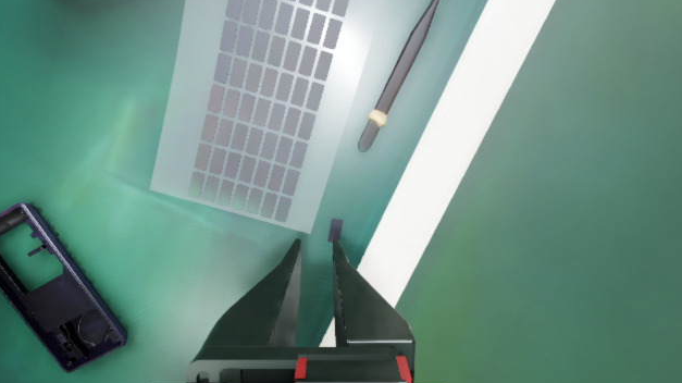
**Question:** Describe the move, relative to the hand, that would put the fingertips at point (387, 130). (in cm) Number only. Count right and down and forward as positive.
**Answer:** [+4.6, -6.6, +6.0]

**Question:** What's the distance between the gripper's fingertips and the white strip at (490, 76), in cm? Number only.
**Answer:** 16.2

**Question:** How far are the tips of the gripper jaws from the black tweezers, in cm? Number only.
**Answer:** 13.4

**Question:** Would a move to the left bring the gripper in line with point (608, 188)? Return a boolean.
**Answer:** false

**Question:** What forward distance along the gripper's axis separates the fingertips from point (608, 188), in cm? Number only.
**Answer:** 6.2

